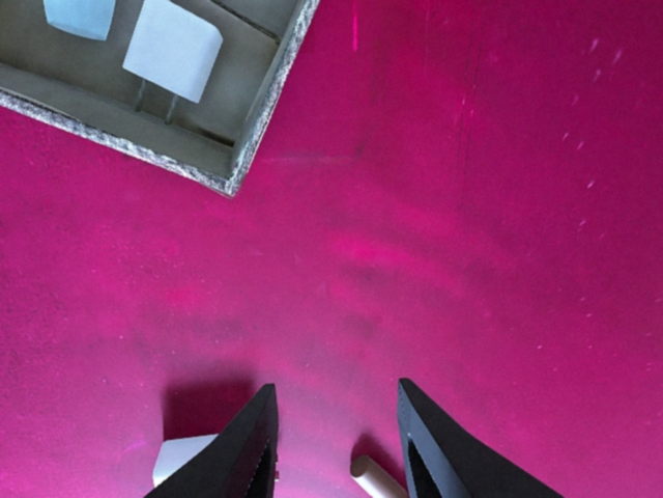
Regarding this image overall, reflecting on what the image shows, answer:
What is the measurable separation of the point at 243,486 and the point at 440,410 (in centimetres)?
4.4

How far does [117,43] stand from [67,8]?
2.2 cm

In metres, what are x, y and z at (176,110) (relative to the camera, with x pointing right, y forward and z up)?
(-0.067, 0.168, 0.060)

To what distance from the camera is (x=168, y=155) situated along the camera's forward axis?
0.406 feet

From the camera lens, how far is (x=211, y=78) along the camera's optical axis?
167 millimetres

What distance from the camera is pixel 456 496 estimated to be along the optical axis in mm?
64

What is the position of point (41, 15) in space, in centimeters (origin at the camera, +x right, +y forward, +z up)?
(-11.3, 15.2, 9.2)

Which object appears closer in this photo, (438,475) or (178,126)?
(438,475)

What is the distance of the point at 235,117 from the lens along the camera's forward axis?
17.3 centimetres

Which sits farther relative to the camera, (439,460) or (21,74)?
(21,74)

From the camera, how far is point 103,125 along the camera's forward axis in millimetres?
127

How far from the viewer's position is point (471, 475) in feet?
0.203

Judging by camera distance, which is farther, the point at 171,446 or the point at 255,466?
the point at 171,446

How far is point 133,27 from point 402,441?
181mm

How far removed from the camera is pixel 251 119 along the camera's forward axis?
14.8 centimetres

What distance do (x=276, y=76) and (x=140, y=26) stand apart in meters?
0.066

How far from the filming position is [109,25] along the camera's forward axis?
15.0 cm
